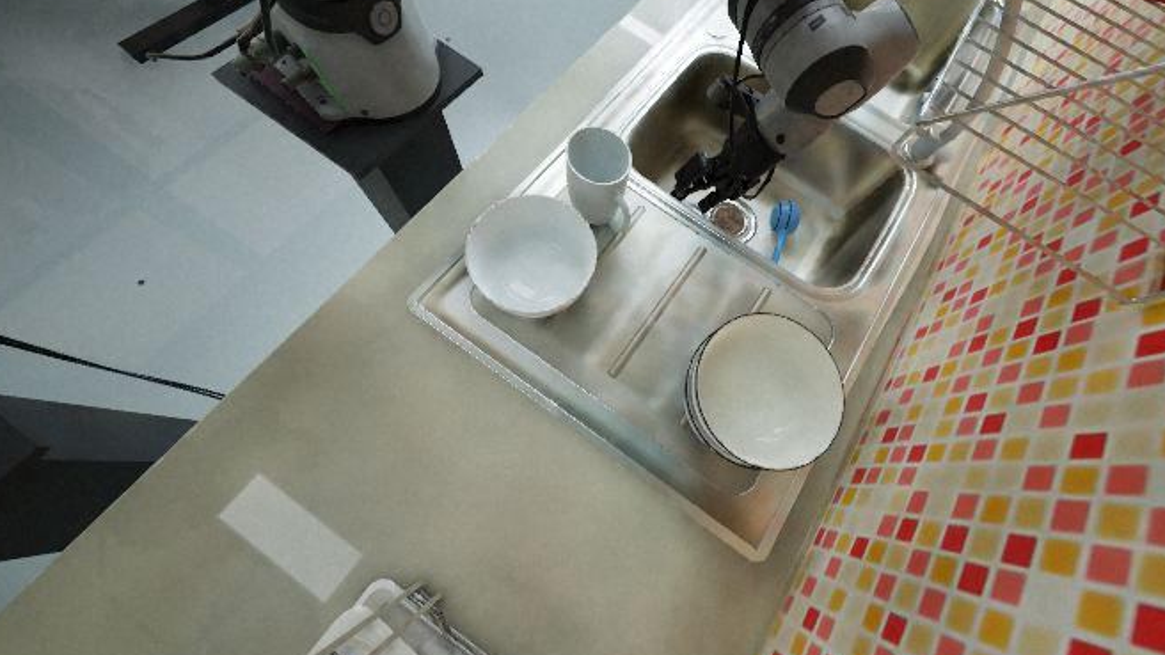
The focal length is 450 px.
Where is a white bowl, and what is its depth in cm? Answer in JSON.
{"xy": [776, 380], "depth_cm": 50.8}
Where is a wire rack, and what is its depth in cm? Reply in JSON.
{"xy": [1135, 73], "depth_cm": 21.6}
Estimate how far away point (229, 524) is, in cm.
43.5
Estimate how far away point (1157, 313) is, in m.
0.29
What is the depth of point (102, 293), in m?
1.22
